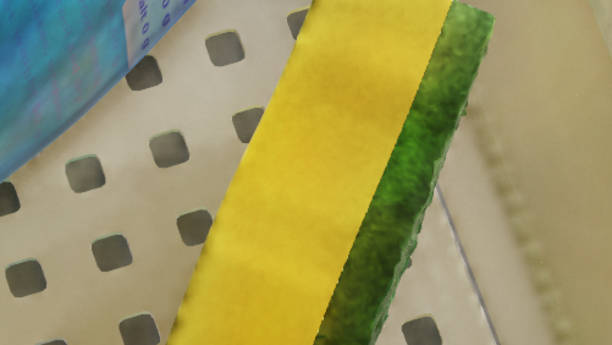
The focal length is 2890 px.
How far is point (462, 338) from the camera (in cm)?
52.6
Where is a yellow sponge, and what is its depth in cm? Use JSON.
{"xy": [287, 217], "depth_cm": 45.1}
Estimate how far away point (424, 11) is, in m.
0.468
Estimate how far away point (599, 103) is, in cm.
51.1
